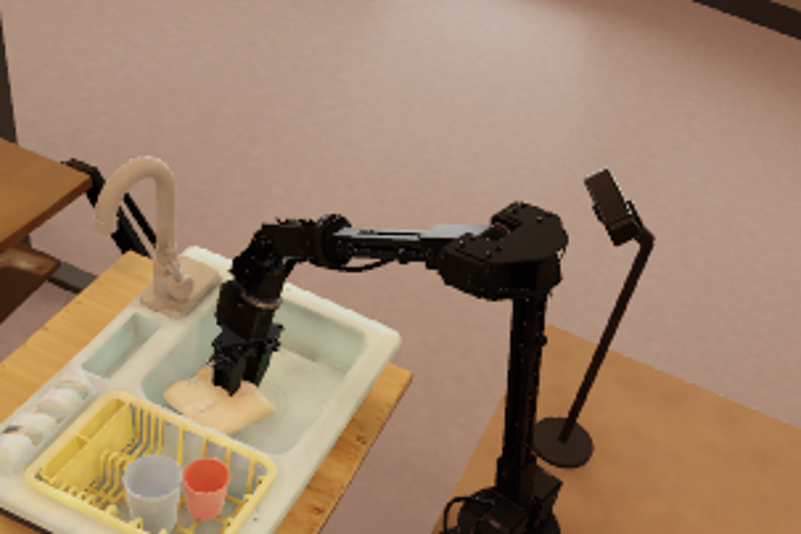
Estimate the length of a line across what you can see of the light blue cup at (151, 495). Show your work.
Actual span ≈ 4.3 cm
Edge pixels: (127, 495), (179, 495)
Span in the image = 179 - 127 = 52 px
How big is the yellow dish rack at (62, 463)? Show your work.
Actual span ≈ 18.8 cm
Edge pixels: (63, 432), (245, 518)
Span in the image = √((245 - 63)² + (518 - 432)²) = 201 px
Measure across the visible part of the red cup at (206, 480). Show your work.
Actual span ≈ 5.8 cm
Edge pixels: (206, 457), (206, 520)
Span in the image = 520 - 457 = 63 px
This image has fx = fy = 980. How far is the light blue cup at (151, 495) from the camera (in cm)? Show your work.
Distance from the camera = focal length × actual span / span in the image = 980 × 4.3 / 52 = 81.0 cm
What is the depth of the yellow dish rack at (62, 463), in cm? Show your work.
Distance from the camera = focal length × actual span / span in the image = 980 × 18.8 / 201 = 91.7 cm
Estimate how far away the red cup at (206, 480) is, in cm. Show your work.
Distance from the camera = focal length × actual span / span in the image = 980 × 5.8 / 63 = 90.2 cm
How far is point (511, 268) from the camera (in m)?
0.740
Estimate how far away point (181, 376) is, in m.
1.035
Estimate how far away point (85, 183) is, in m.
1.161
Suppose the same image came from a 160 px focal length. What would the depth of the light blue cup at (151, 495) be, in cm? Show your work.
Distance from the camera = focal length × actual span / span in the image = 160 × 4.3 / 52 = 13.2 cm
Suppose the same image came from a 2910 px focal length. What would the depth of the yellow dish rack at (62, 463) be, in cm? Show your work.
Distance from the camera = focal length × actual span / span in the image = 2910 × 18.8 / 201 = 272.2 cm
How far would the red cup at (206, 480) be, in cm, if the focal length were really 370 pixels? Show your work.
Distance from the camera = focal length × actual span / span in the image = 370 × 5.8 / 63 = 34.1 cm
